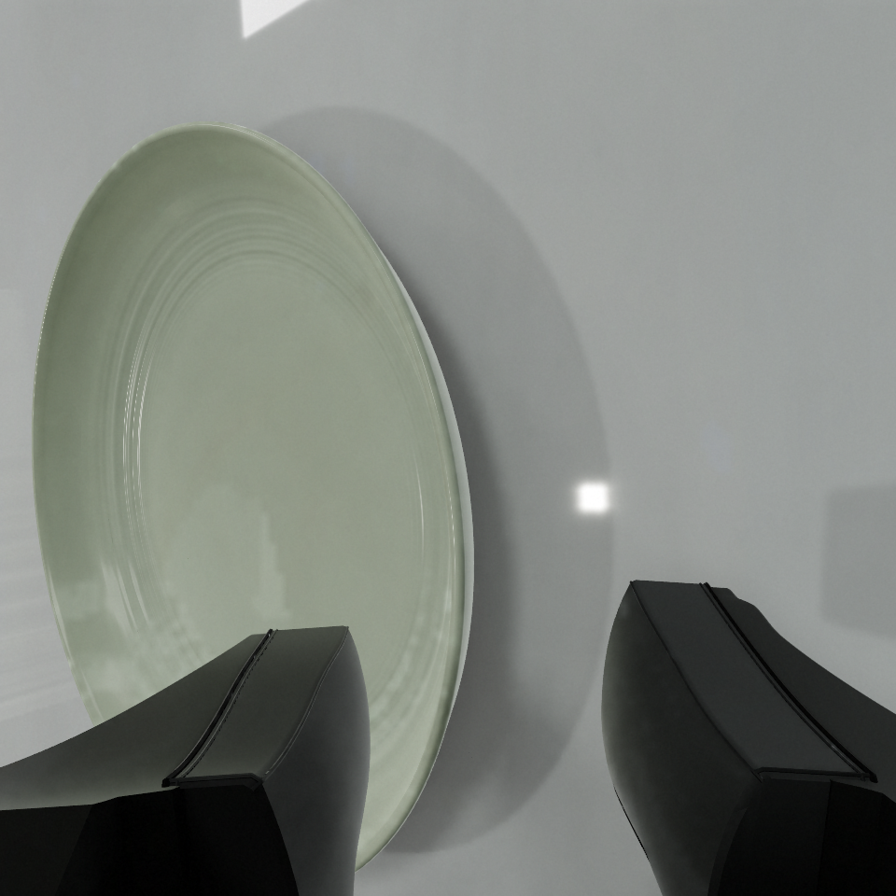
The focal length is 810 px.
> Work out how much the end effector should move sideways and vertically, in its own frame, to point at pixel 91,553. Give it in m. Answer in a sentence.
The sideways and vertical offset from the gripper's axis to pixel 91,553 is 0.126 m to the left and 0.023 m down.
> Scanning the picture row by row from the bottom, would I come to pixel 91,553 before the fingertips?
No.
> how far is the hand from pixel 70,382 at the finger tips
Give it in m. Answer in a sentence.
Measured from the fingertips, pixel 70,382 is 0.212 m away.
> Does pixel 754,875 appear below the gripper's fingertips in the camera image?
Yes.
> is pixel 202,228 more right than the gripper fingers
No
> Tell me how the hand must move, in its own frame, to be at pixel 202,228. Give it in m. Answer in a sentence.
Using the gripper's own axes, the move from the fingertips to pixel 202,228 is 0.074 m to the left, 0.080 m up and 0.130 m forward.
